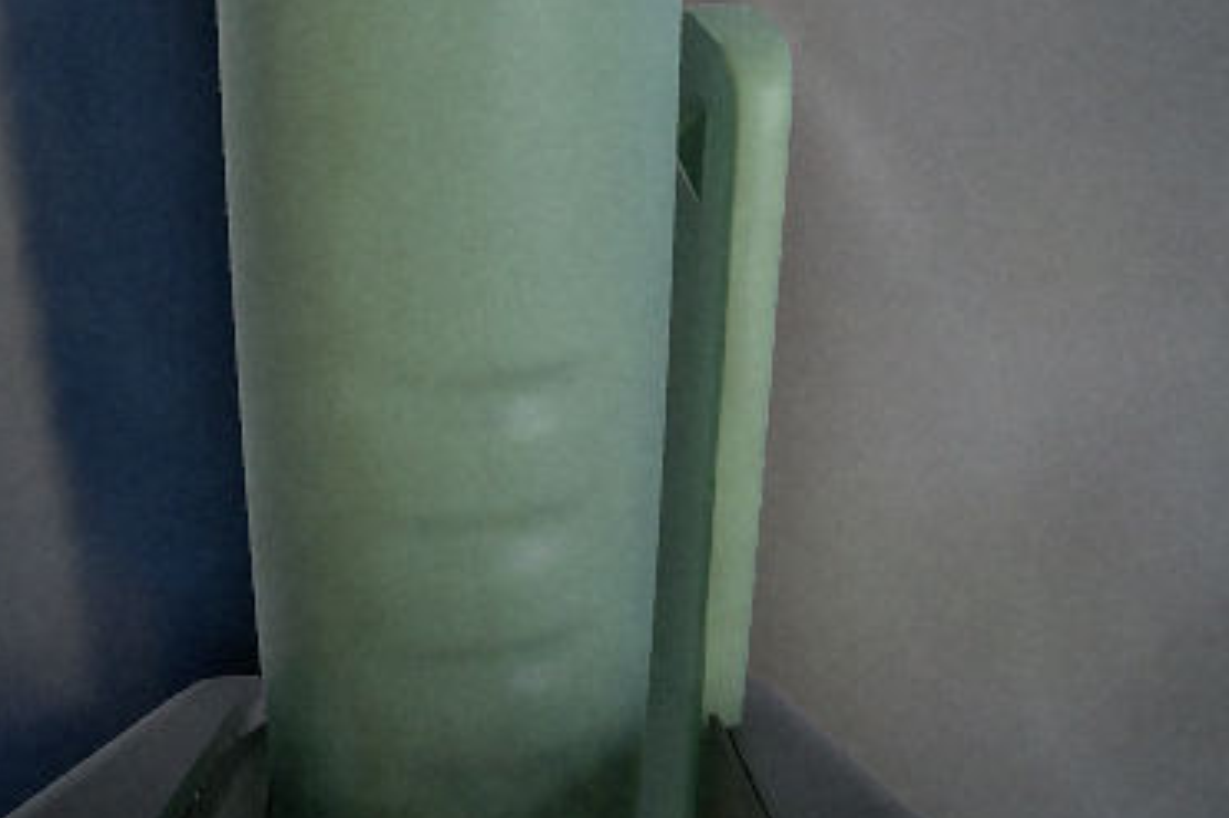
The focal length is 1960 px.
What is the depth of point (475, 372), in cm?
5.6
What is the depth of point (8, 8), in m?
0.066
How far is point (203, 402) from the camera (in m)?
0.074
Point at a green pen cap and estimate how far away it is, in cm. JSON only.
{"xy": [591, 296], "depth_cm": 5.6}
